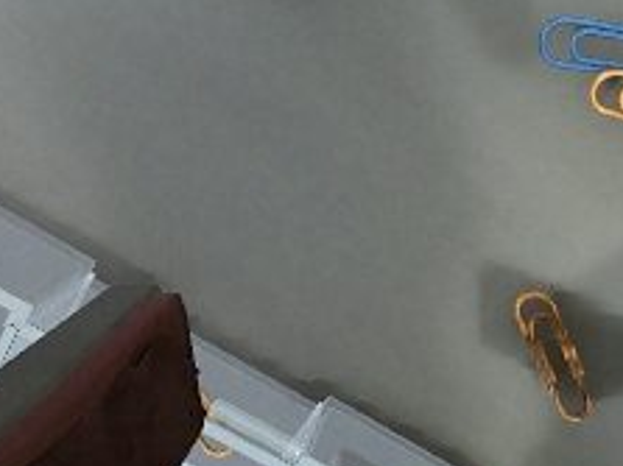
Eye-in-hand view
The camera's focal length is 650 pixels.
The distance between the lens and the blue paper clip near [596, 23] is 4.2 in.
The camera depth at the spot at [252, 121] is 5.1 in.
The spot at [74, 26] lies at roughly 5.2 in from the camera.
